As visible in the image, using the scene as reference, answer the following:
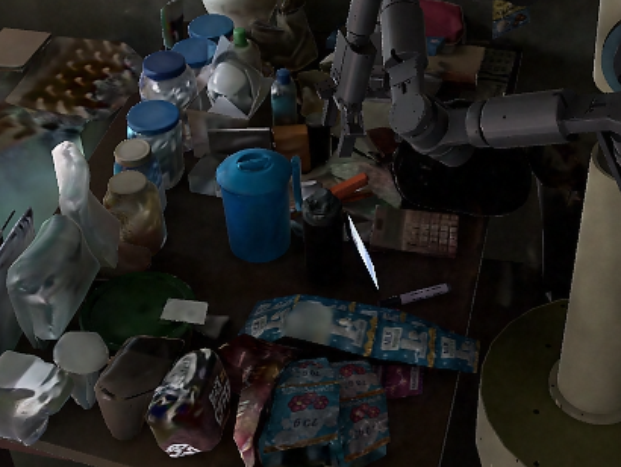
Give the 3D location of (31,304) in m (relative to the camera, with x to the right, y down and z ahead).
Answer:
(-0.459, 0.115, 1.855)

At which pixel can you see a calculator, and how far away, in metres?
(405,235), 2.162 metres

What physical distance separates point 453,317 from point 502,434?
0.379 metres

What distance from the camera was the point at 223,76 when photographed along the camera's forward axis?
2307 millimetres

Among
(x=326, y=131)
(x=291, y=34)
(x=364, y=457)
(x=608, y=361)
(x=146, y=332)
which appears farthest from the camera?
(x=291, y=34)

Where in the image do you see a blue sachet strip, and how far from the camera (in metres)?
[386,343], 1.897 metres

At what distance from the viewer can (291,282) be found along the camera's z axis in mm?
2095

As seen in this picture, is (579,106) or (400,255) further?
(400,255)

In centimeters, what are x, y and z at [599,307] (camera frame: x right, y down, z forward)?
(53.8, 13.7, 209.3)

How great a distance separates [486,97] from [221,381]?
104.0cm

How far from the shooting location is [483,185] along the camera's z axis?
215.2 cm

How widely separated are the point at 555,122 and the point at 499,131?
8.8 centimetres

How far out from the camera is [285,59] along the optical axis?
2482 mm

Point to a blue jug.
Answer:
[255, 226]

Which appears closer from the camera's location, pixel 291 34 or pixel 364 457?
pixel 364 457

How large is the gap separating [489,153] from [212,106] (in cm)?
57.9

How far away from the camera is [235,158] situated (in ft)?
6.758

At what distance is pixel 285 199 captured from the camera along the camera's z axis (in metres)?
2.065

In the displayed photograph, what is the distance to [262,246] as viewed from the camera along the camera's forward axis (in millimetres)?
2102

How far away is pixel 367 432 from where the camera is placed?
1.758m

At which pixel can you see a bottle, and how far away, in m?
(288, 105), 2.291 m
